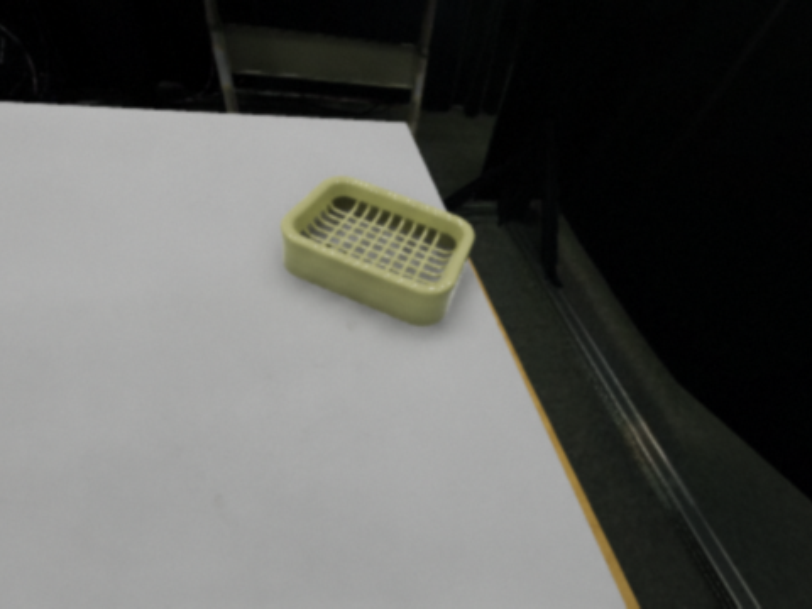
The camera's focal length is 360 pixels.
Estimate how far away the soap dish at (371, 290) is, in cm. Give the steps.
Actual span ≈ 12.4 cm
Edge pixels: (289, 210), (459, 281)
Span in the image = √((459 - 289)² + (281 - 210)²) = 184 px
Distance = focal length × actual span / span in the image = 360 × 12.4 / 184 = 24.3 cm
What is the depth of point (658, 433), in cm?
95.0
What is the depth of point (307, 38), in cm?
131.8
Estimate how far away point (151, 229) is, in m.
0.255
